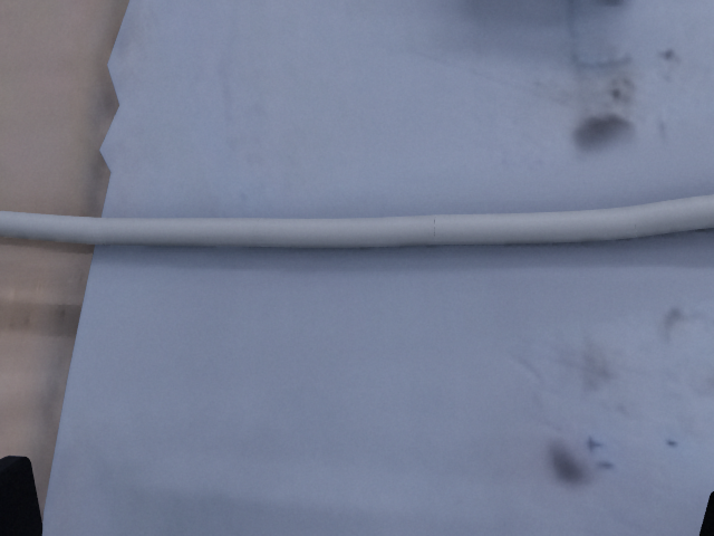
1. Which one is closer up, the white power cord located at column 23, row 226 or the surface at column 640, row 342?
The surface at column 640, row 342
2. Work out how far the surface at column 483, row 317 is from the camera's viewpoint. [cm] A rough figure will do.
20 cm
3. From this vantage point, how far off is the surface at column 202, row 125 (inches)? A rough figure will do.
9 in
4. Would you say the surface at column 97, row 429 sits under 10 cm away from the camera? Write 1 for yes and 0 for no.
0
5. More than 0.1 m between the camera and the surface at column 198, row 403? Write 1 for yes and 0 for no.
1
